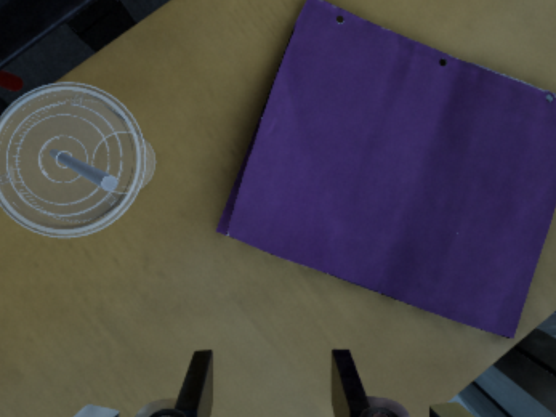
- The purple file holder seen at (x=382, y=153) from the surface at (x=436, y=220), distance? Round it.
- about 0.08 meters
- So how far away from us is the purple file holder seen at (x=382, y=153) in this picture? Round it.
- about 0.38 meters
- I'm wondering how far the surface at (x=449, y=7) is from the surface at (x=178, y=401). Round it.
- about 0.41 meters
